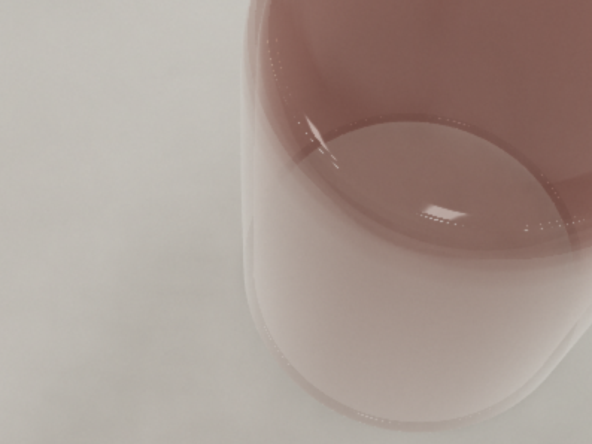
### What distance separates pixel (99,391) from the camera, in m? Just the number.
0.207

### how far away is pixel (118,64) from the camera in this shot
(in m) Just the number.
0.232

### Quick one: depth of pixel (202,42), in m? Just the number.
0.234

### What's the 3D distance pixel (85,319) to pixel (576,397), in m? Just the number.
0.096

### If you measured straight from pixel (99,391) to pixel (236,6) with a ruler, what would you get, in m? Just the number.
0.089

